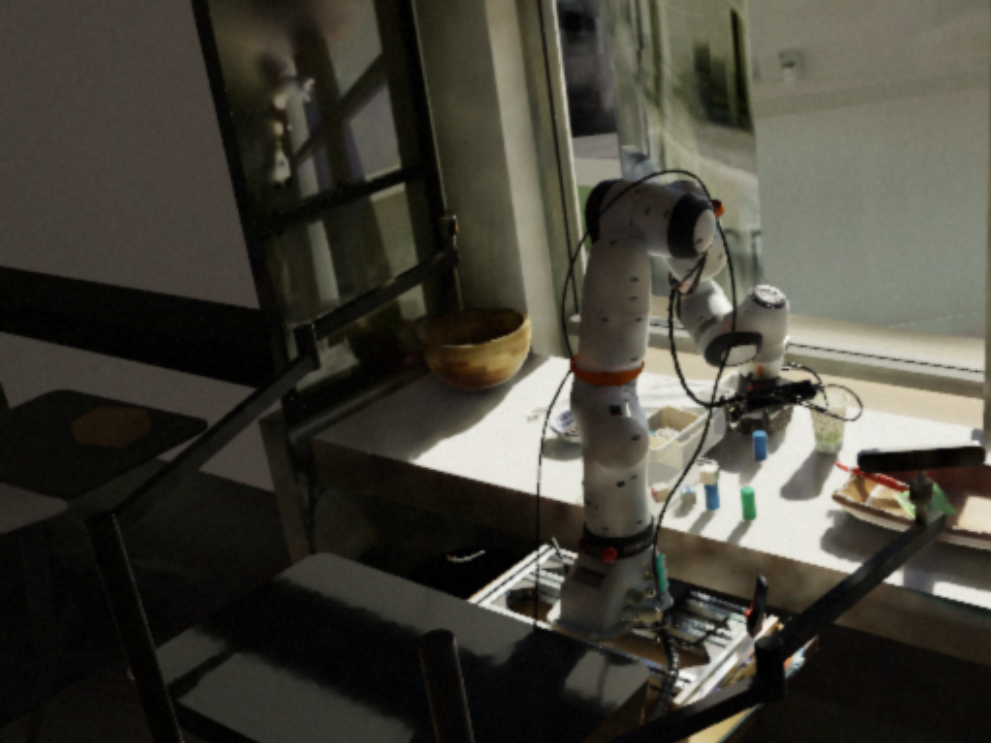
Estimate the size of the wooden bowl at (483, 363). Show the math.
Real size ~ 27.1 cm
Edges: (424, 357), (529, 339)
Size in pixels = sqrt((529 - 424)**2 + (357 - 339)**2) = 107 px
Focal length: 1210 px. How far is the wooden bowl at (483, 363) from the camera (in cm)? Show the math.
Depth = focal length * real size / size in pixels = 1210 * 27.1 / 107 = 306.5 cm
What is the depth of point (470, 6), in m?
3.021
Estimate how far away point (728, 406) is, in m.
2.373
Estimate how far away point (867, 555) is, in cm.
223.6
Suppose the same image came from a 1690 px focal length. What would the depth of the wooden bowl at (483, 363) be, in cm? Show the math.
Depth = focal length * real size / size in pixels = 1690 * 27.1 / 107 = 428.0 cm
